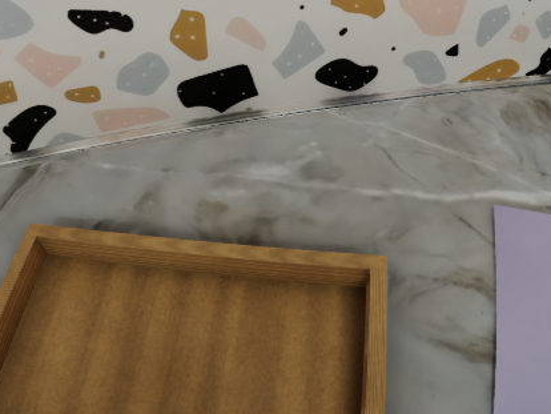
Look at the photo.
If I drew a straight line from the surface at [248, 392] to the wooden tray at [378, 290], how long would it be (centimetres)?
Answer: Roughly 7.4 centimetres in a straight line.
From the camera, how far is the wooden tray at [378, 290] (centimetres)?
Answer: I'd estimate 21.9 centimetres.
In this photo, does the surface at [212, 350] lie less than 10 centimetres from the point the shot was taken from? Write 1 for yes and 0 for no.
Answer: 0
